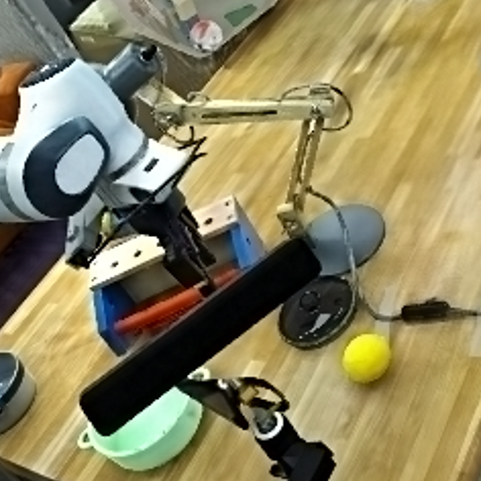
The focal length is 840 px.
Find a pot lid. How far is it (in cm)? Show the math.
Location: (316, 302)
Edge pixels: (284, 340), (354, 286)
Size in pixels = √((354 − 284)² + (340 − 286)²) = 88 px
Physical size ≈ 11.9 cm
Distance from the camera = focal length × physical size / size in pixels = 840 × 11.9 / 88 = 113.6 cm
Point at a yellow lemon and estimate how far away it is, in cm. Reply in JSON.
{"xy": [361, 355], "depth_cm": 100.8}
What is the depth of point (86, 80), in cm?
90.9
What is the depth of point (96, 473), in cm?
112.0
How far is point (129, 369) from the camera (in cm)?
51.0
